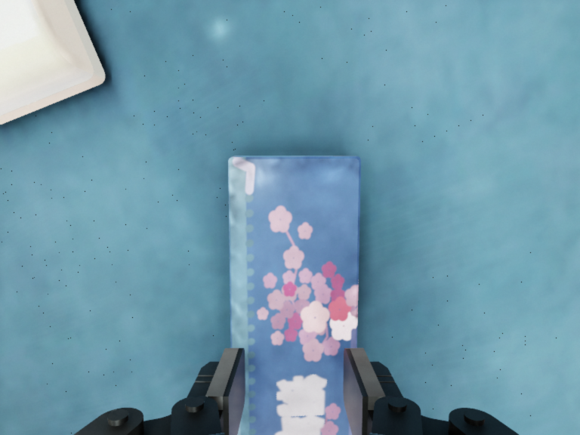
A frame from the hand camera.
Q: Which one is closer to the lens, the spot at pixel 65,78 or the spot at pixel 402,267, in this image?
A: spot at pixel 65,78
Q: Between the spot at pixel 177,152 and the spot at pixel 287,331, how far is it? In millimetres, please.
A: 92
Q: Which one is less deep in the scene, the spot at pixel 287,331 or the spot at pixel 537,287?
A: spot at pixel 287,331
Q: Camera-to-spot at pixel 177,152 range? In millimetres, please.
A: 195
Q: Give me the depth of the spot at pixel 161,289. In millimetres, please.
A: 202
